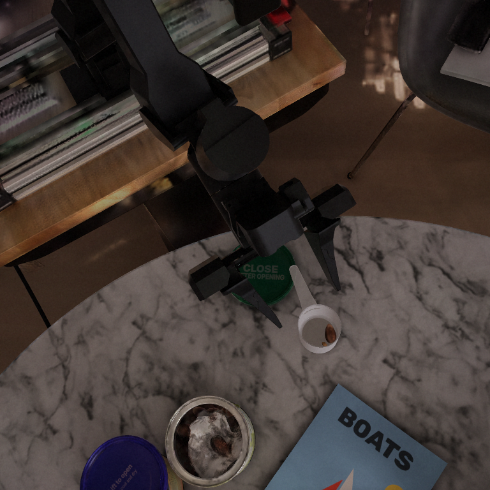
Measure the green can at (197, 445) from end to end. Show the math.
Real size ~ 9.3 cm
Edge pixels: (168, 461), (250, 419)
Size in the image = sqrt((250 - 168)**2 + (461 - 419)**2) = 92 px
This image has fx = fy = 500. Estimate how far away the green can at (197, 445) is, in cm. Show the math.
Distance from the camera = focal length * real size / size in the image = 500 * 9.3 / 92 = 50.5 cm
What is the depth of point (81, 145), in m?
0.703
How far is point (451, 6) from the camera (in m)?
1.074
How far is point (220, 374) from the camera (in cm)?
58.1
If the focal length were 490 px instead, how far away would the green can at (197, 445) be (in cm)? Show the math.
Distance from the camera = focal length * real size / size in the image = 490 * 9.3 / 92 = 49.5 cm
